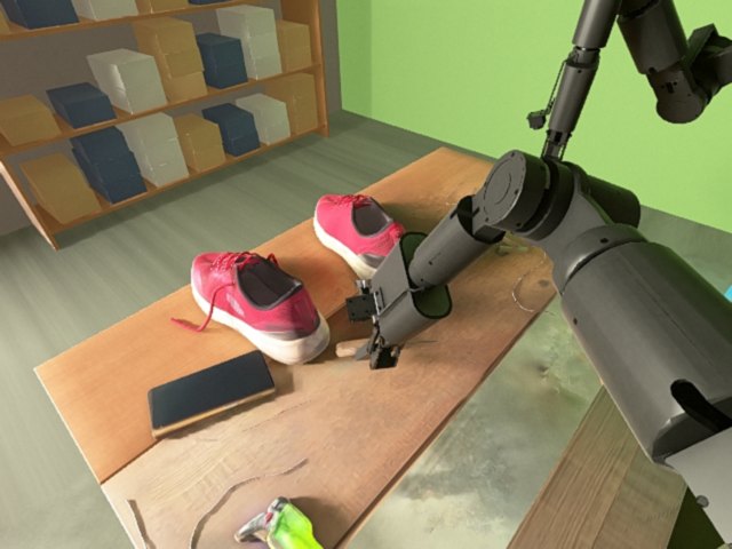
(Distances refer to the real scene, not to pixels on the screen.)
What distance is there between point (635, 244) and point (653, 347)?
6.4 centimetres

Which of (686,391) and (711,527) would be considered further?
(711,527)

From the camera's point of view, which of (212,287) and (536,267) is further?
(536,267)

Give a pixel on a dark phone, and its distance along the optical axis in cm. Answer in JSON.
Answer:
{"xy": [245, 376], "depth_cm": 57.9}

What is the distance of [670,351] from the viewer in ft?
0.560

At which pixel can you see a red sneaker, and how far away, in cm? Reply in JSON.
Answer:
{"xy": [269, 331], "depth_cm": 58.8}

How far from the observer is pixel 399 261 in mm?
431

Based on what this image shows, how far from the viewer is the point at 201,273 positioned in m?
0.666

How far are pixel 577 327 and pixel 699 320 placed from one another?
58mm

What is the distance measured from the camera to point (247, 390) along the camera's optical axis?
562 millimetres

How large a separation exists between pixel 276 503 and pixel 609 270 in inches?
16.00

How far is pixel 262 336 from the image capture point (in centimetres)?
60.3

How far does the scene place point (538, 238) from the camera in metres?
0.308

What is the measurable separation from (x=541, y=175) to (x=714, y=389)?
170 mm

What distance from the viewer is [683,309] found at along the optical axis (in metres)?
0.180

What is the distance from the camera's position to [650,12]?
0.576m

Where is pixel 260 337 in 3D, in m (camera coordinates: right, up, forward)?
(-0.153, -0.092, 0.607)

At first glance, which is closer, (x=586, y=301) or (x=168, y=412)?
(x=586, y=301)

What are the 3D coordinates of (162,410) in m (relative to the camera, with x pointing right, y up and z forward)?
(-0.263, -0.175, 0.542)
